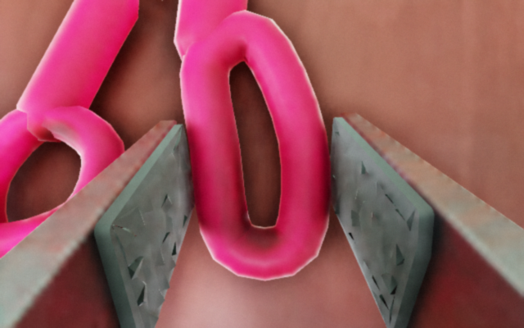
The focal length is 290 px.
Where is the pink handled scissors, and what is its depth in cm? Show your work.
Pixel: (241, 38)
Opposite edges: (189, 144), (324, 126)
Span in the image = sqrt((324 - 189)**2 + (144 - 126)**2) = 136 px
Real span ~ 3.5 cm
Distance from the camera = focal length * real span / span in the image = 290 * 3.5 / 136 = 7.5 cm
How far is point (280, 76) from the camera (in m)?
0.075
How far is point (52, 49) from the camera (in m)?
0.078
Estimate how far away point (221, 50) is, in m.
0.076
